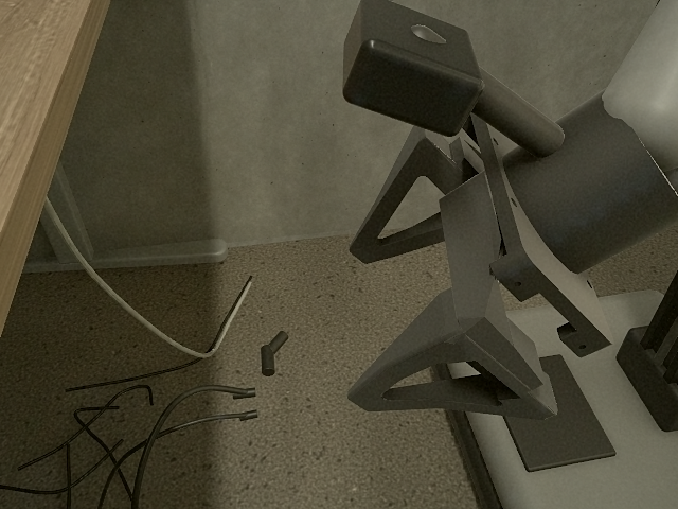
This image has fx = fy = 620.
**Question:** The point at (219, 260) is how far from the camera? Answer in a sentence.
**Answer:** In this image, the depth of the point at (219, 260) is roughly 156 centimetres.

**Question:** How far are the point at (320, 464) and the point at (335, 101) from each other? Answer in a sentence.
**Answer:** Going straight from the point at (320, 464) to the point at (335, 101) covers 77 centimetres.

**Question:** Which lies at the greater depth: the point at (635, 142) or the point at (341, 170)? Answer in a sentence.
**Answer:** Between the point at (635, 142) and the point at (341, 170), the object deeper in the scene is the point at (341, 170).

**Question:** Tell me how far it is between the point at (195, 360) and the point at (635, 142). Answer in a sentence.
**Answer:** Between the point at (195, 360) and the point at (635, 142), the distance is 123 centimetres.

**Question:** The point at (195, 360) — depth? Answer in a sentence.
**Answer:** The estimated depth of the point at (195, 360) from the camera is 134 centimetres.

**Question:** From the viewpoint of this shot, is the point at (220, 47) under 160 centimetres away? Answer yes or no.
**Answer:** yes

